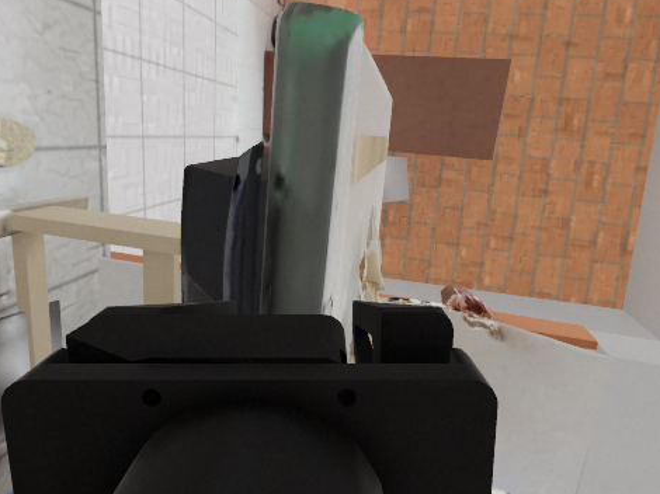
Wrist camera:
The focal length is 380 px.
Q1. Give me the side offset to the flat tan strip @ (357, 146), measured from the fingertips.
A1. right by 4.0 centimeters

Q2. Would the tool's pointing direction hit within 3 centimeters of pixel (205, 187)? Yes or no?
A2. no

Q3. Find the left/right offset of pixel (256, 230) relative to the tips of the gripper.
A3. left by 2.8 centimeters

Q4. Along the direction of approach, how far does the flat tan strip @ (357, 146) lie ahead of the tips?
A4. ~14.9 centimeters

Q5. Tell me the gap between the fingertips and pixel (231, 285).
A5. ~6.1 centimeters

Q6. Need the vertical delta between the gripper's pointing axis and the flat tan strip @ (357, 146) in end-effector coordinates.
A6. up by 8.0 centimeters

